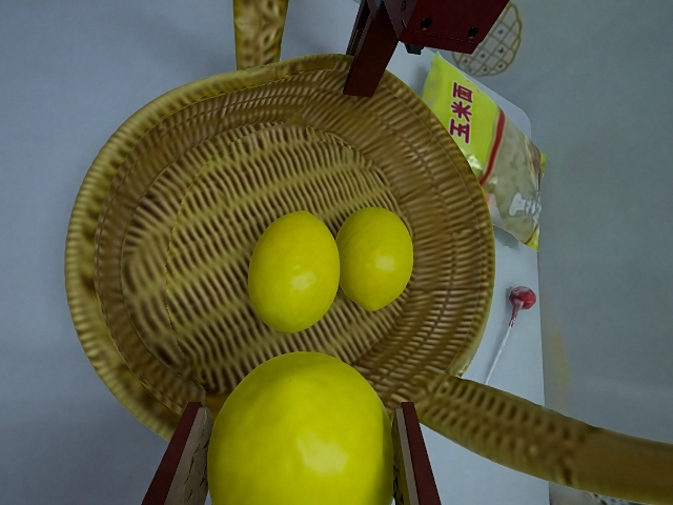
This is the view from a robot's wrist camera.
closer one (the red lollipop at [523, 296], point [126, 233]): point [126, 233]
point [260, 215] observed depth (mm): 254
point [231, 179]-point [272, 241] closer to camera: point [272, 241]
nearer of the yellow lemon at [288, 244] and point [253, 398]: point [253, 398]
